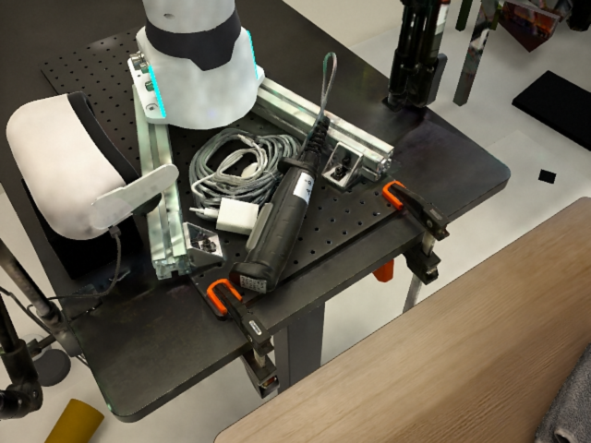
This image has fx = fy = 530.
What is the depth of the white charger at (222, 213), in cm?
66.2
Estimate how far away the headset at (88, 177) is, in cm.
59.4
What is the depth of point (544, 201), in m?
1.710
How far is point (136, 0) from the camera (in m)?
1.053
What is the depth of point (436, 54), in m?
0.730
